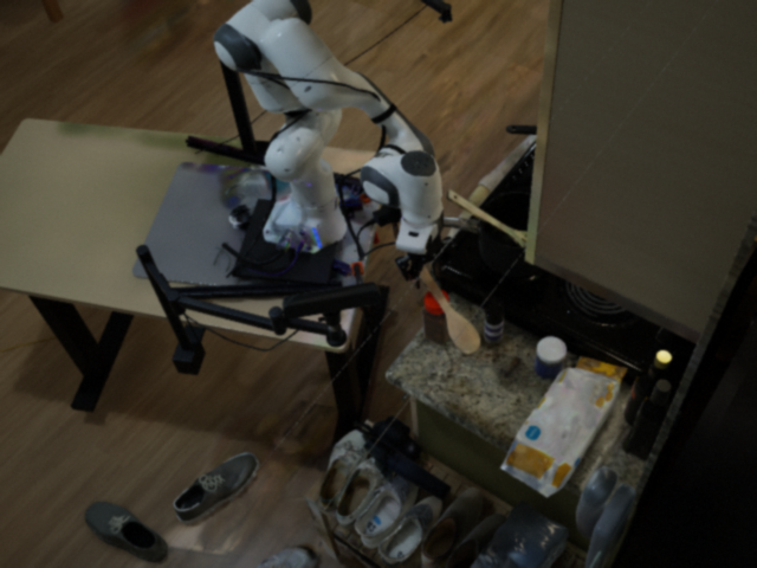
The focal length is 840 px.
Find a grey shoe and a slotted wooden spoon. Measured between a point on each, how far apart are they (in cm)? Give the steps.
Grey shoe: at (217, 494), depth ~ 263.6 cm
Slotted wooden spoon: at (461, 204), depth ~ 195.2 cm
Difference in the image plane ~ 109.5 cm
Depth difference = 263.6 - 195.2 = 68.4 cm
Total distance = sqrt(difference in the image plane**2 + depth difference**2) = sqrt(109.5**2 + 68.4**2) = 129.1 cm
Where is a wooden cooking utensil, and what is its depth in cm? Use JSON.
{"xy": [471, 337], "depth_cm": 182.6}
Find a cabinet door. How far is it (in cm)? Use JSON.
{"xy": [547, 90], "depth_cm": 110.2}
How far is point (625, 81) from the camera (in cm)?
101.5
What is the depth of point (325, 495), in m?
2.196
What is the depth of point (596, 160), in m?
1.137
